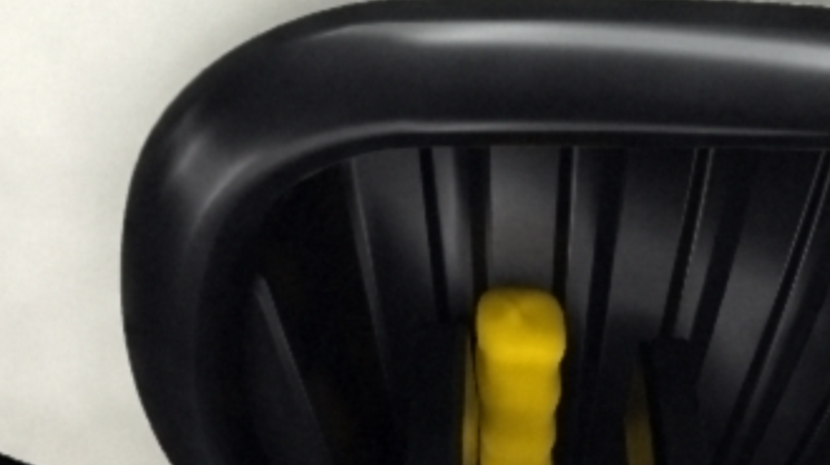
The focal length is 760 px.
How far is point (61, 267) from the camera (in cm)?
11.2
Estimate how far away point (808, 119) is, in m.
0.057
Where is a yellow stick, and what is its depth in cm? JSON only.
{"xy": [509, 456], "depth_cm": 11.8}
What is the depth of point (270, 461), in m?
0.109
